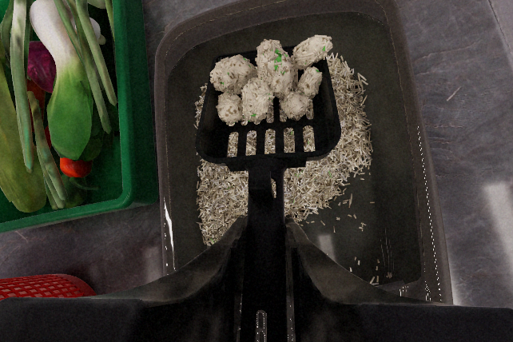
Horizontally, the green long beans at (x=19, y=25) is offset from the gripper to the left.
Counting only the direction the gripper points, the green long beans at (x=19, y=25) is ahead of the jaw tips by 0.23 meters.
